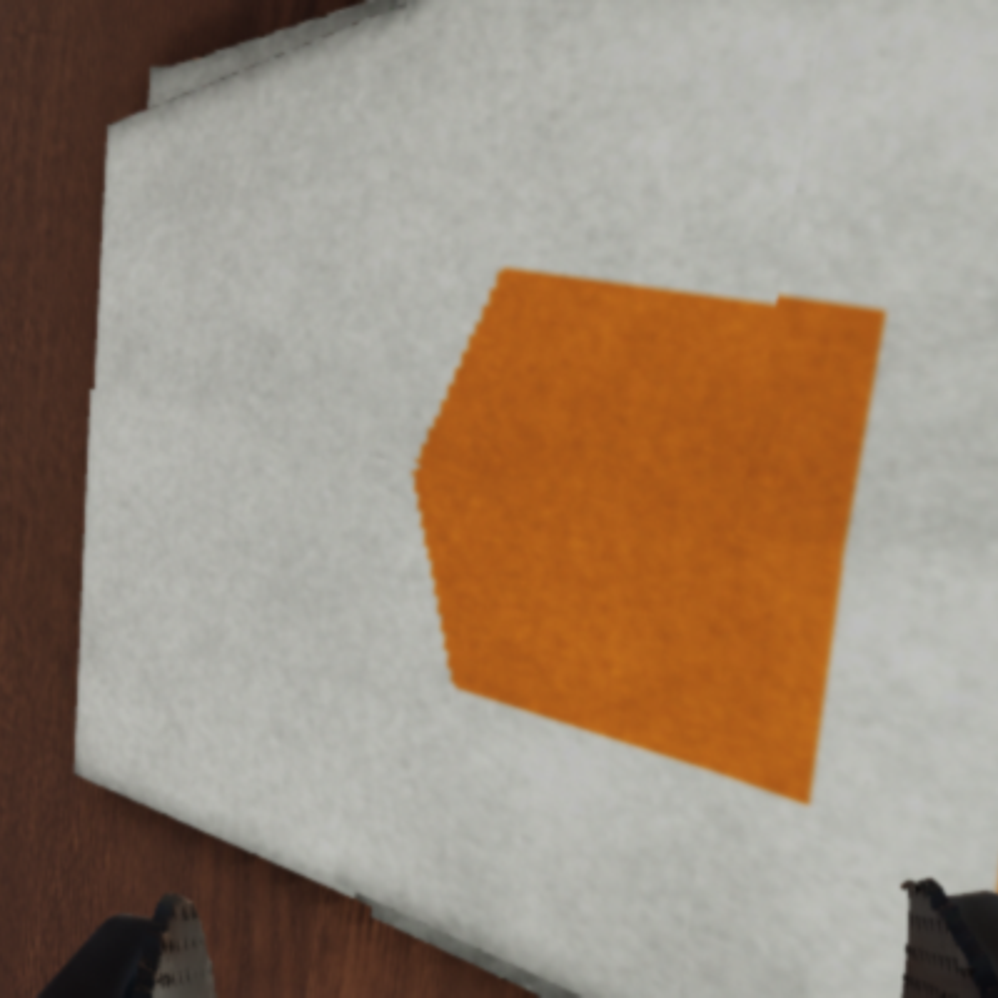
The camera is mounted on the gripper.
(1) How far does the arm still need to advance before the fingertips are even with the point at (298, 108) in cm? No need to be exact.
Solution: That'd be 22 centimeters.
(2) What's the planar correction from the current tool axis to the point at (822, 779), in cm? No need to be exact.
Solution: To line the gripper up with the point at (822, 779) in its own frame, it should move 4 centimeters to the right and 8 centimeters down.
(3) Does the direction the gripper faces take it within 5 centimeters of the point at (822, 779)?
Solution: No.
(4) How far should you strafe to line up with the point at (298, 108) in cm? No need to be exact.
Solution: It's 4 centimeters to the left.
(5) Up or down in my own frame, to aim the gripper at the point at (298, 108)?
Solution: In the gripper's own frame, the vertical direction toward the point at (298, 108) is down.
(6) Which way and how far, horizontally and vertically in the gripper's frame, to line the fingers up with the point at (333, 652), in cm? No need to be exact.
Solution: Move the gripper 3 centimeters to the left and 10 centimeters down.
